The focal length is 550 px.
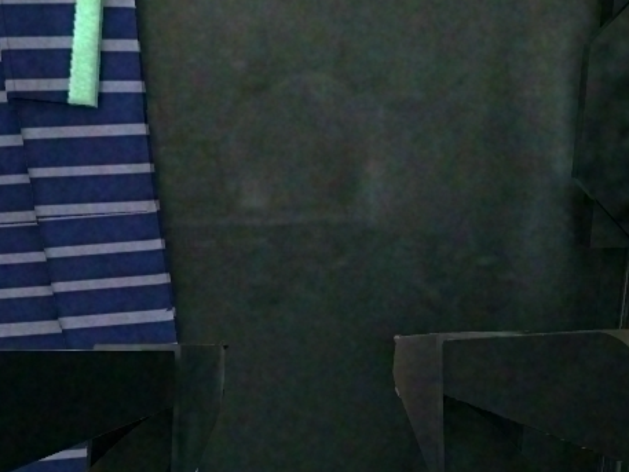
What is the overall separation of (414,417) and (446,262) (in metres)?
0.32

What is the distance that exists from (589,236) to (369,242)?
0.15 metres

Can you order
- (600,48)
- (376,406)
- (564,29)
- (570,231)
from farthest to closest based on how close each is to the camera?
(376,406)
(570,231)
(564,29)
(600,48)

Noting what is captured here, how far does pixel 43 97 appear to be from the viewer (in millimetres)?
365

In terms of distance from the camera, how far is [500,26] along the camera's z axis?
373 mm

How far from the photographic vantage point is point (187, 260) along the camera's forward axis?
403 millimetres

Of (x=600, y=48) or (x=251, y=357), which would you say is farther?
(x=251, y=357)

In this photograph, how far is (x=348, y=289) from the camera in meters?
0.41

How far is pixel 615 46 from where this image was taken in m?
0.34

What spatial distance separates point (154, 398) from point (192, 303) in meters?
0.34

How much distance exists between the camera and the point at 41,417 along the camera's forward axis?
52mm

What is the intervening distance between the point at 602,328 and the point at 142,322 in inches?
13.78

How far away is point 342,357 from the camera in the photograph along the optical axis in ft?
1.38

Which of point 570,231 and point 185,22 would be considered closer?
point 185,22

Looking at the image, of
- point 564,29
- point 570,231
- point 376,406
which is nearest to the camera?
point 564,29

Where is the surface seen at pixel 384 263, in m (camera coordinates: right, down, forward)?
(0.052, 0.021, 0.406)

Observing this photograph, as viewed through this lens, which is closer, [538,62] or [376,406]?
[538,62]

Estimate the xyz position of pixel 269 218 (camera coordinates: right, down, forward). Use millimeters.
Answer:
(-33, -13, 397)

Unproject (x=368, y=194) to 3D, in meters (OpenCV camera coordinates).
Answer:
(0.039, -0.029, 0.395)

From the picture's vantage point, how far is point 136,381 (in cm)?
7.3

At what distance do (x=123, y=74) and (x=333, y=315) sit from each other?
0.22 metres

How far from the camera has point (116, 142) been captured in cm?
37.6

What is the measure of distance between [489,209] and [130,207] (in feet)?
0.84
